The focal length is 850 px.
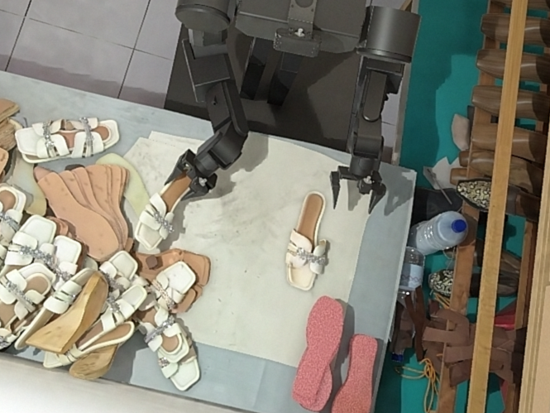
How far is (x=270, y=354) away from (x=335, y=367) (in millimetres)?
166

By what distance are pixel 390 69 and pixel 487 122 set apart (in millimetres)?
324

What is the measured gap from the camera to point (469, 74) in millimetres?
2455

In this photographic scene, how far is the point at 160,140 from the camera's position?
2171 millimetres

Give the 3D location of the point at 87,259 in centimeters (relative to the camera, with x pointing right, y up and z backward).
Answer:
(-45.3, -12.8, -202.8)

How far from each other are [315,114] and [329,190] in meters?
0.611

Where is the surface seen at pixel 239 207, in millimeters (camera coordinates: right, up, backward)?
(-91, -2, -2169)

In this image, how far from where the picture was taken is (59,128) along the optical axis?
84.44 inches

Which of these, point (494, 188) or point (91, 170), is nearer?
point (494, 188)

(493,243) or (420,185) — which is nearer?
(493,243)

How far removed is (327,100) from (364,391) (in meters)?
1.054

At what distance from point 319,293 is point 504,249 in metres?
0.577

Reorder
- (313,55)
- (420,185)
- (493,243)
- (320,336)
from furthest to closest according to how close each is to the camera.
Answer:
1. (420,185)
2. (320,336)
3. (493,243)
4. (313,55)

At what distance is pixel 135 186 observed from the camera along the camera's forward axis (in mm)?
2134

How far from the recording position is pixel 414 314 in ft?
7.359

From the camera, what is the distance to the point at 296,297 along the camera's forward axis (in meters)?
2.151

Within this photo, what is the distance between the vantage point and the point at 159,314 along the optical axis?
2.021m

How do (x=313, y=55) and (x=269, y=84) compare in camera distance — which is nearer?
(x=313, y=55)

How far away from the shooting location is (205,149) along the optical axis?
198.3 centimetres

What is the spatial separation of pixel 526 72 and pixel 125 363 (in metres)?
1.258

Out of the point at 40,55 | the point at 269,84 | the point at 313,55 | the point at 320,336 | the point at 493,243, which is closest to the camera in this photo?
the point at 313,55

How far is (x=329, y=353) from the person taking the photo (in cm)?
206.6

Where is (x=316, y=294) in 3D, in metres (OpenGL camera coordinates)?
(0.104, -0.221, -2.159)
